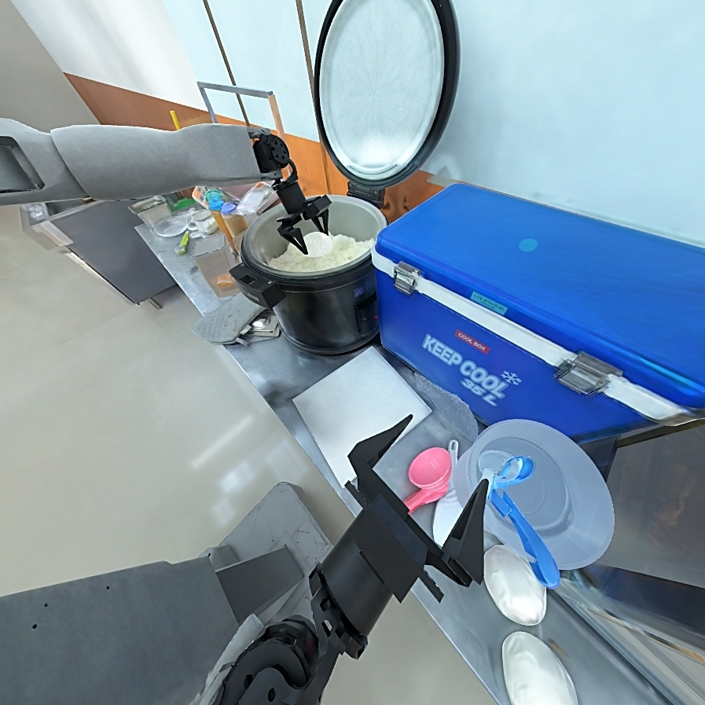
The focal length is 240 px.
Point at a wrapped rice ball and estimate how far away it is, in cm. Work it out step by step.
Pixel: (530, 689)
Opposite edges: (505, 682), (567, 672)
Size in pixels = √((567 - 505)² + (682 - 672)²) = 63 px
Physical size ≈ 9.0 cm
Distance = focal length × physical size / size in pixels = 240 × 9.0 / 63 = 34.3 cm
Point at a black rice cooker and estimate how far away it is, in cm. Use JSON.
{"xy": [406, 61], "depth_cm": 49.8}
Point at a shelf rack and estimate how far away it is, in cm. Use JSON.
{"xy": [267, 95], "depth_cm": 72.3}
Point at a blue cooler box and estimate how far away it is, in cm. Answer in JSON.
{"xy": [491, 311], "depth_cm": 37.3}
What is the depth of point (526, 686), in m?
0.340
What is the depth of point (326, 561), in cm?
20.7
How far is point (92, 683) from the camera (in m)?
0.252
